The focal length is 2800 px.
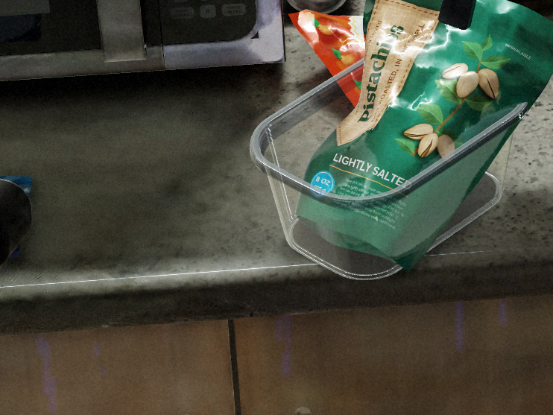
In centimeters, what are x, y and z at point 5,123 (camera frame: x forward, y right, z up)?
(206.9, -20.0, 6.2)

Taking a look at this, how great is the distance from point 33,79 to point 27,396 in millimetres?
262

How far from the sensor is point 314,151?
1.938 metres

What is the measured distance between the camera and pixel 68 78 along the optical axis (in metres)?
2.113

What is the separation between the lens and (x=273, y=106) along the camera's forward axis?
206.8 cm

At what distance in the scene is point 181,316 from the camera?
1.912 m

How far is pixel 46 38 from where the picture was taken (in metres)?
2.045

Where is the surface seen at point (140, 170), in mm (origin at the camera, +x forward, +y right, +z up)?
(2010, -98, 26)

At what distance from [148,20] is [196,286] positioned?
236mm

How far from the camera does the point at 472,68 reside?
1905 millimetres

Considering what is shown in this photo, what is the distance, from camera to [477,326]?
1975mm

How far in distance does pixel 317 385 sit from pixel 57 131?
0.885ft

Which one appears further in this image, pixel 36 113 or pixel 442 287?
pixel 36 113

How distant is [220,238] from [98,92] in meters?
0.212

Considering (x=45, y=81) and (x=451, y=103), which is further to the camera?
(x=45, y=81)

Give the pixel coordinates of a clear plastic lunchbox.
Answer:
(441,188)

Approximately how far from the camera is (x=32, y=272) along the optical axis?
192.0 centimetres
